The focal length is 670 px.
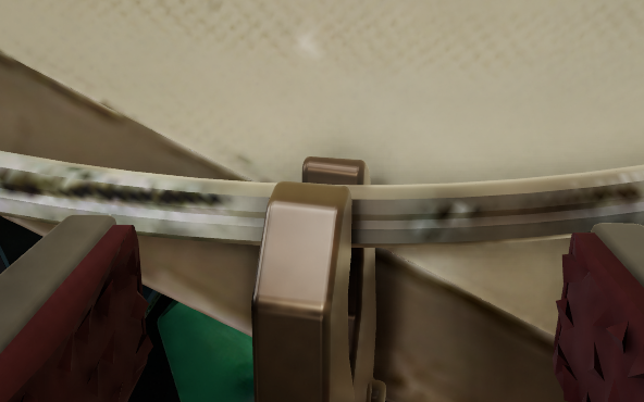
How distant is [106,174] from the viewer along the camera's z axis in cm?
8.9

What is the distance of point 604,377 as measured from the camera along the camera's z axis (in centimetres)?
5.9

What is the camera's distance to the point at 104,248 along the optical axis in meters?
0.06

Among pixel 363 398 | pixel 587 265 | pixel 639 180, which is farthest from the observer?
pixel 363 398

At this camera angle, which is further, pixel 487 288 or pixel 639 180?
pixel 487 288

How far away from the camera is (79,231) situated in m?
0.07

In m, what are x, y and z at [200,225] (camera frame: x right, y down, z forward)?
(-0.016, 0.003, 0.089)

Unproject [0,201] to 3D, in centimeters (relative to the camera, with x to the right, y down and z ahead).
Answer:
(-4.2, 0.0, 8.8)

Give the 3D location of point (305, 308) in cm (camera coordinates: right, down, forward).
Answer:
(-0.2, 1.2, 7.7)

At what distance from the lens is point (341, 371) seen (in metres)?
0.09

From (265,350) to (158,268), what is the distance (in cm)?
5.3

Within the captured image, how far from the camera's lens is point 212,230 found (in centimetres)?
8.9

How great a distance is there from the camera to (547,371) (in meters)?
0.13

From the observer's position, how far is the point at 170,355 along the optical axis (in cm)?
65.8

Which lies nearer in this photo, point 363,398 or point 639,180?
point 639,180

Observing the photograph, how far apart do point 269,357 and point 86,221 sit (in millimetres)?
27

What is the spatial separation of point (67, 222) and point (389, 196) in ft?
0.13

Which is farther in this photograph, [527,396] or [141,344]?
[527,396]

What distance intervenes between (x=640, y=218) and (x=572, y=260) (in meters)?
0.03

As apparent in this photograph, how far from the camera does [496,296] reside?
0.12 metres

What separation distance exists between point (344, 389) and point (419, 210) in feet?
0.09

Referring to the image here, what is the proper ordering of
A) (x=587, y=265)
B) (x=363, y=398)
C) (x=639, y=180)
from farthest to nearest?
(x=363, y=398)
(x=639, y=180)
(x=587, y=265)

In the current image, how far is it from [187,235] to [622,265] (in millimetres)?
53
